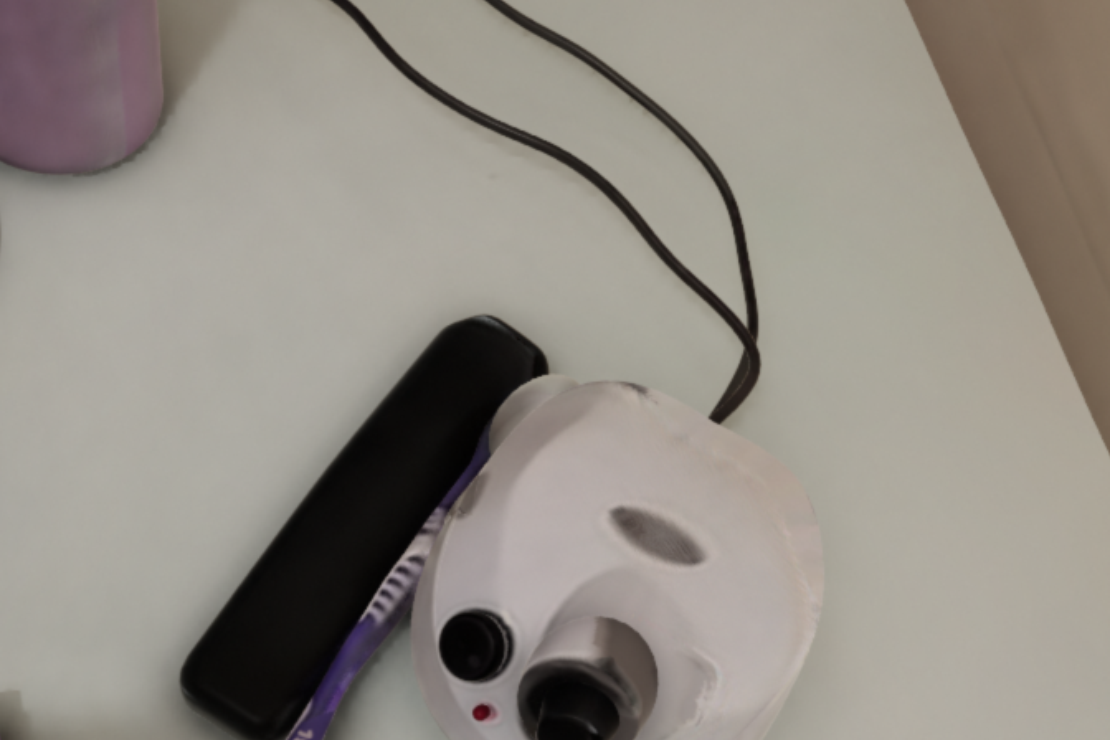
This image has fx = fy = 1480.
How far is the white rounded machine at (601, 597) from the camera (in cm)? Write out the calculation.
Physical size: about 12.6 cm
Endpoints: (444, 522), (791, 689)
Size in pixels = sqrt((791 - 444)^2 + (689 - 522)^2) = 385 px
Distance from the camera = focal length * physical size / size in pixels = 1480 * 12.6 / 385 = 48.4 cm
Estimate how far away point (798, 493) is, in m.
0.506
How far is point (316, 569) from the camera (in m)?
0.521
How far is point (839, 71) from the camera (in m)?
0.695
